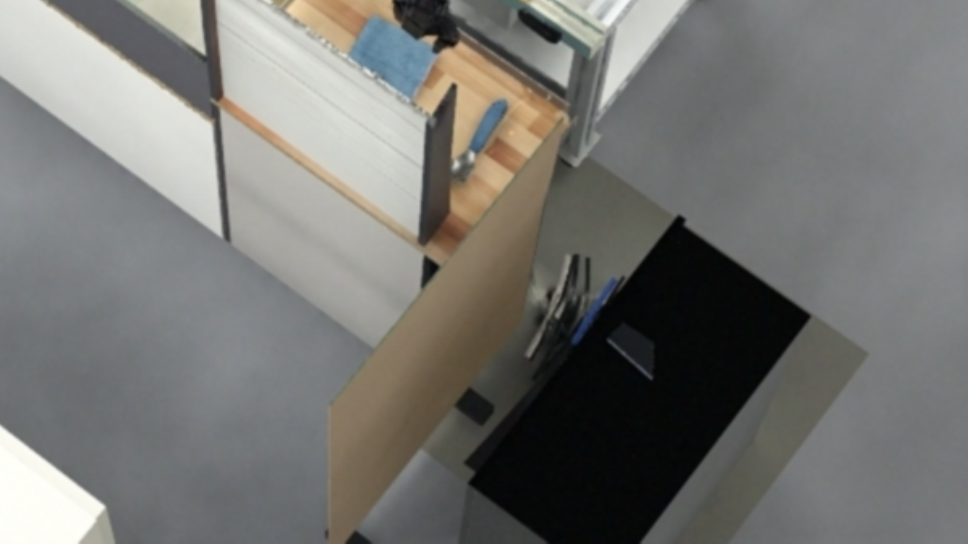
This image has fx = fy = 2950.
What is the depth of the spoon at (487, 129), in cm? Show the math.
True span ≈ 12.7 cm
Edges: (453, 181), (506, 101)
Apparent span = sqrt((506 - 453)^2 + (181 - 101)^2) = 96 px
Depth = focal length * true span / apparent span = 2950 * 12.7 / 96 = 390.3 cm
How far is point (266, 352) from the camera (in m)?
4.189
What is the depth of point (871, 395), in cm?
417.0
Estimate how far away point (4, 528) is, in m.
3.375
